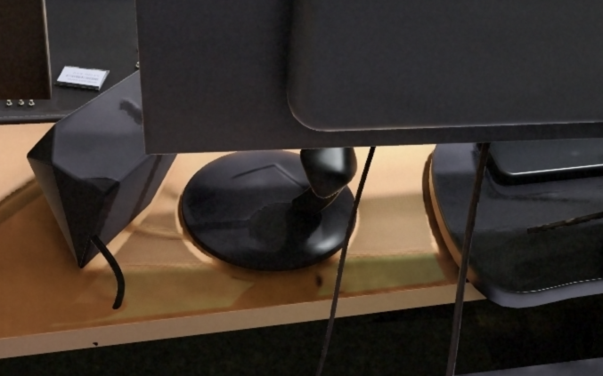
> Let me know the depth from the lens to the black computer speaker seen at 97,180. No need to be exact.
57 cm.
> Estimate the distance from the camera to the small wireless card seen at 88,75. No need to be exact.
73 cm.
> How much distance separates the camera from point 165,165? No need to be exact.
64 cm.
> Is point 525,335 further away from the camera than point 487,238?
Yes.
